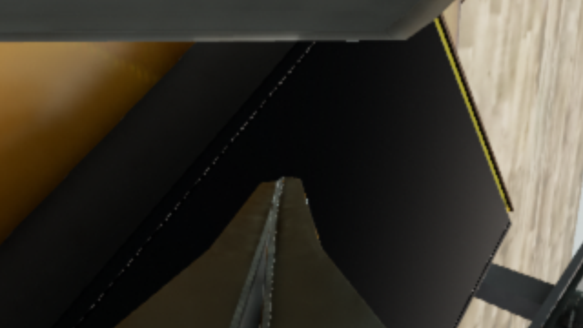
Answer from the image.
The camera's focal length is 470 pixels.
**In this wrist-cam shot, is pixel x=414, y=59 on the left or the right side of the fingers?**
Right

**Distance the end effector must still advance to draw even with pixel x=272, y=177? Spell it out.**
Forty-one millimetres

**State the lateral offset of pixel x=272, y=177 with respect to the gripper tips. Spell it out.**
Left six millimetres

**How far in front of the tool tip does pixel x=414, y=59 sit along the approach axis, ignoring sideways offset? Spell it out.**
One hundred five millimetres

